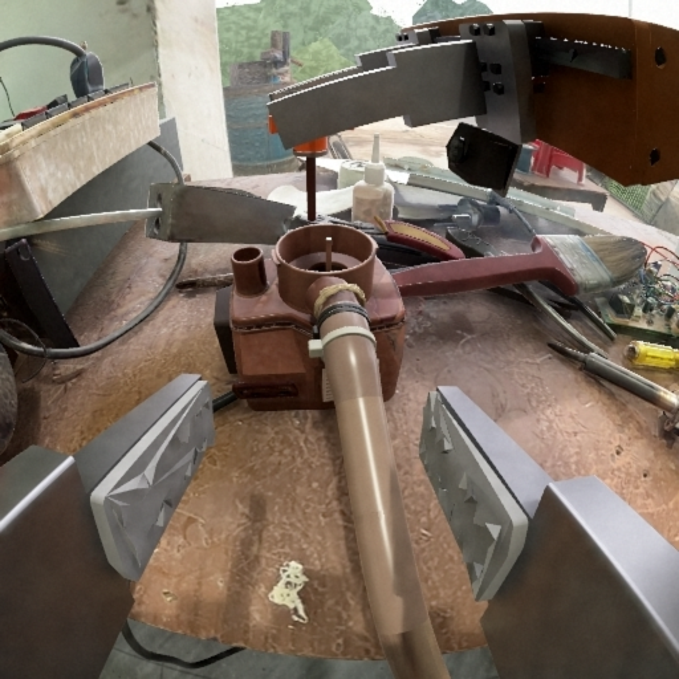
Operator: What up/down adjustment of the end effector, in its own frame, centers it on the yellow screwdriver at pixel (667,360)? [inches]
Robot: 1.1 inches down.
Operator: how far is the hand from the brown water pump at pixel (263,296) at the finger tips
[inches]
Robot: About 3.9 inches.
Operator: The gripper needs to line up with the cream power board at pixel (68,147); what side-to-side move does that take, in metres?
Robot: 0.158 metres to the left.
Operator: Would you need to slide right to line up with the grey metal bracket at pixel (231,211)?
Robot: No.
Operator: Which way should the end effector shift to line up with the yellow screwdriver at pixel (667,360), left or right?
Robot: Right.
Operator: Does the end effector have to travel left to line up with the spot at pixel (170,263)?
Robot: Yes.
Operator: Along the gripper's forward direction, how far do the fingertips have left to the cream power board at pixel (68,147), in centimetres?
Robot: About 10.7 centimetres.
